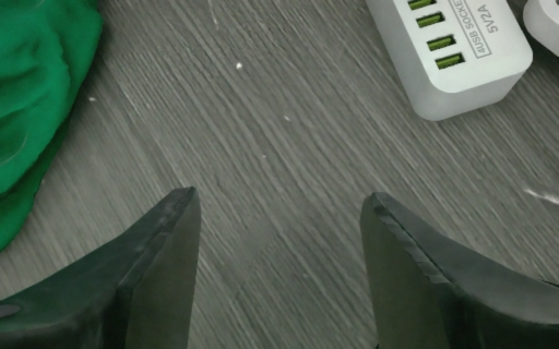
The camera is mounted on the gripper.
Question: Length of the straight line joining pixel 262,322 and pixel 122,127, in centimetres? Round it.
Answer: 11

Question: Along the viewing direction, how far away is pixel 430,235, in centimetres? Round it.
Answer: 11

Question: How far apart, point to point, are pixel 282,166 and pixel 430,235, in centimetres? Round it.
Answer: 16

